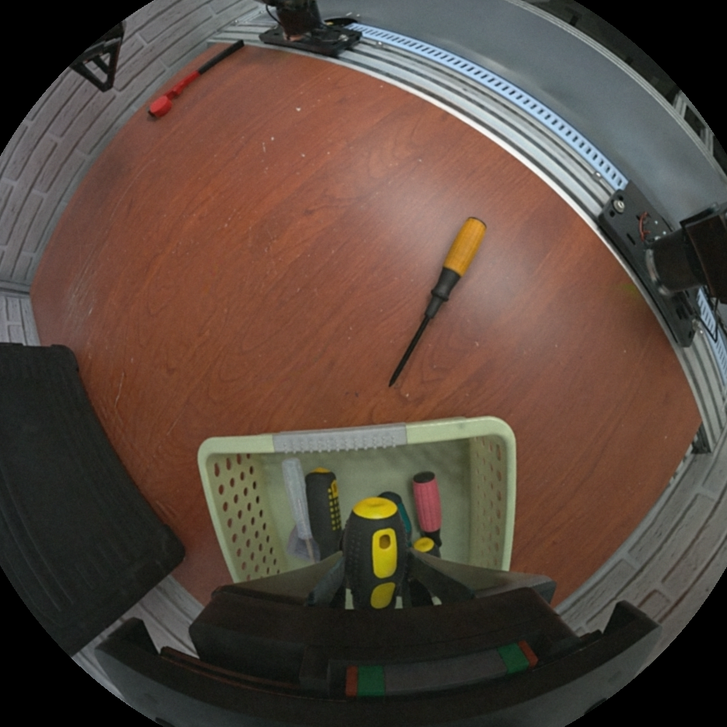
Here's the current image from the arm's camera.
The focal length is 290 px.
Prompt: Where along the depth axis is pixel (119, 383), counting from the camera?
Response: 27.8 centimetres.

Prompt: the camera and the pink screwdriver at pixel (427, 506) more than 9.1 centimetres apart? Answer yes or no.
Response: Yes.

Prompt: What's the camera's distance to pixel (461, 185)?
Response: 23.2 centimetres.

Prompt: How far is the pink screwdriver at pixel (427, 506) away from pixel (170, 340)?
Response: 30.4 centimetres.

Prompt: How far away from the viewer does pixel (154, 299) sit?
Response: 26.9 centimetres.

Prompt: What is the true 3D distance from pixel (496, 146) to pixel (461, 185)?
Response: 8.1 centimetres.

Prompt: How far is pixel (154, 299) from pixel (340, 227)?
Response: 23.1 centimetres.

